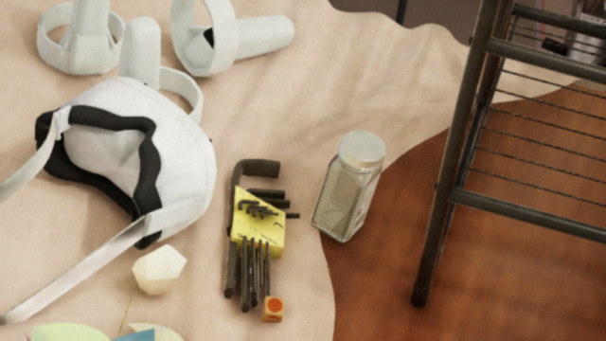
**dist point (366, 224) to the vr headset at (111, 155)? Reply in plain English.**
Taking depth into account, point (366, 224) and the vr headset at (111, 155) are 0.26 meters apart.

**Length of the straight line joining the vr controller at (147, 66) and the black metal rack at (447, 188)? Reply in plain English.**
Measured in 3D, the distance from the vr controller at (147, 66) to the black metal rack at (447, 188) is 0.35 meters.

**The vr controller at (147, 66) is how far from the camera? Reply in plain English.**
Measured from the camera, the vr controller at (147, 66) is 2.22 meters away.

